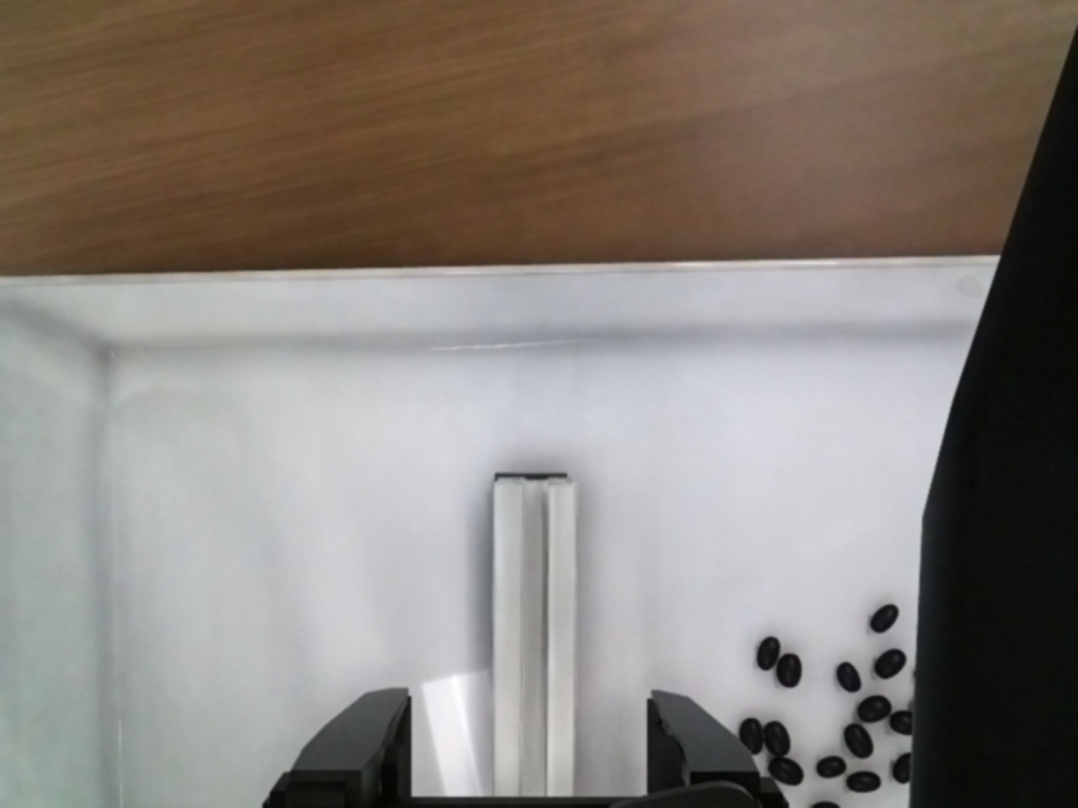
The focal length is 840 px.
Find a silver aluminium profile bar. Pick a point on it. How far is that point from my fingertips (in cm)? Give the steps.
Where the fingertips would meet: pixel (528, 743), depth ~ 19.5 cm
Silver aluminium profile bar: pixel (522, 738), depth ~ 20.3 cm
Ahead = object depth - fingertip depth = 20.3 - 19.5 = 0.8 cm
Right of the fingertips ~ -0.2 cm
Down from the fingertips ~ 0.2 cm
Total distance = sqrt(ahead**2 + right**2 + down**2) = sqrt(0.8**2 + (-0.2)**2 + 0.2**2) = 0.8 cm
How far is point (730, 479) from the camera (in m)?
0.221
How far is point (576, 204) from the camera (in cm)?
22.4
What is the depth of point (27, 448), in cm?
20.2
